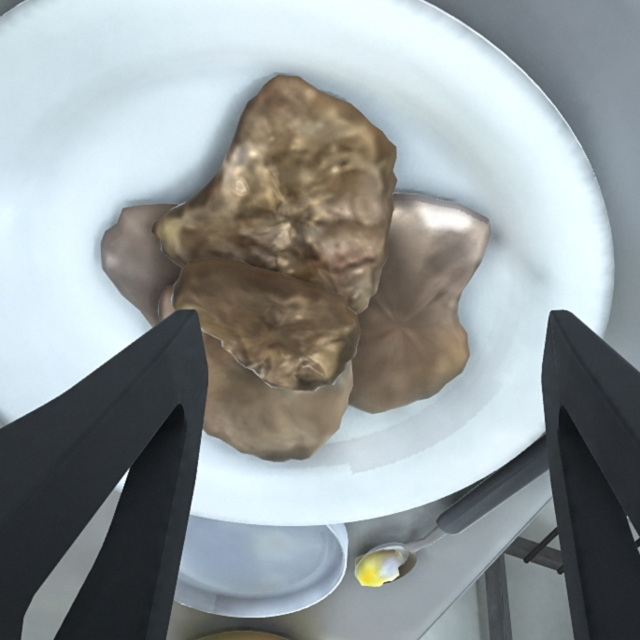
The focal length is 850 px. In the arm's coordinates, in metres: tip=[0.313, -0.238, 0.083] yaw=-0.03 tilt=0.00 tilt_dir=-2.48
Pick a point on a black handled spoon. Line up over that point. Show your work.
Black handled spoon: at (377, 565)
Spot straight below the gripper: (387, 36)
Gap right in the picture ≈ -0.007 m
Gap up in the picture ≈ -0.260 m
Picture right, in the arm's axes = (cos(yaw), sin(yaw)) = (cos(-0.03), sin(-0.03)) = (1.000, -0.030)
Picture up, in the arm's axes = (-sin(yaw), cos(yaw)) = (0.030, 1.000)
Move = gap right * picture right + gap up * picture up = -0.007 * (1.000, -0.030) + (-0.260) * (0.030, 1.000) = (-0.015, -0.260) m
Target = tip + move = (0.313, -0.238) + (-0.015, -0.260) = (0.298, -0.498) m
Length of the move = sqrt((-0.015)^2 + (-0.260)^2) = 0.260 m
Already lined up (within 0.02 m)? 0.260 >= 0.02, so no
